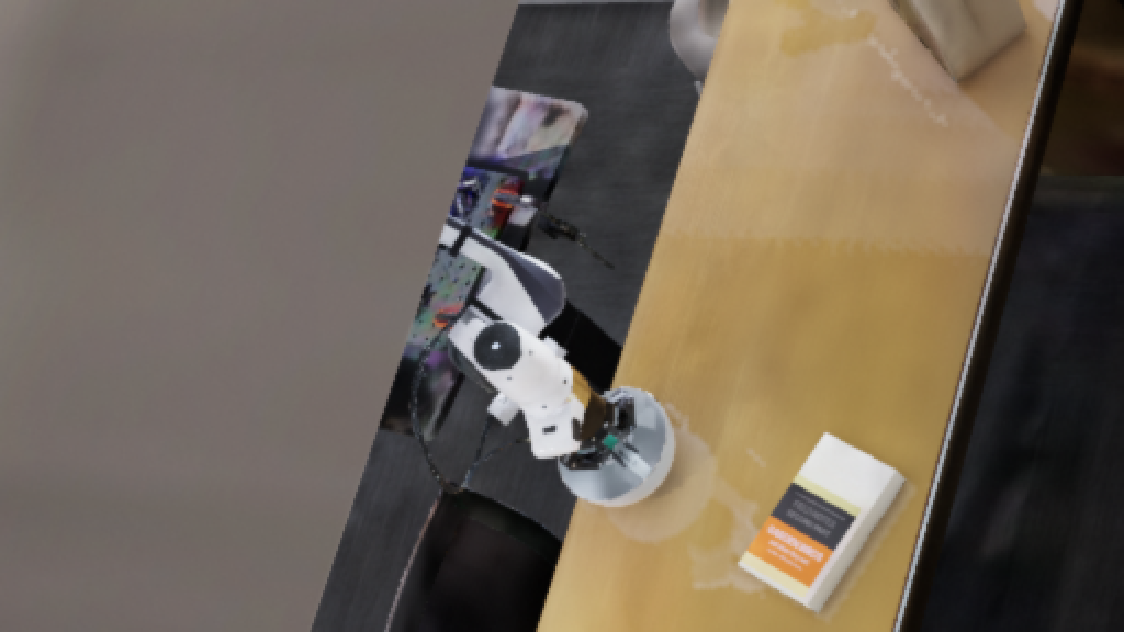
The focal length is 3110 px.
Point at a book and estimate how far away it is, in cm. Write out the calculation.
Location: (802, 556)
Endpoints: (776, 589), (867, 454)
Size in the image = √((867 − 776)² + (589 − 454)²) = 163 px
True size ≈ 21.9 cm
Depth = focal length × true size / size in the image = 3110 × 21.9 / 163 = 417.8 cm
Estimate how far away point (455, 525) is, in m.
4.366
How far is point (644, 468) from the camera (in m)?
4.310
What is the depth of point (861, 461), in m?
4.164
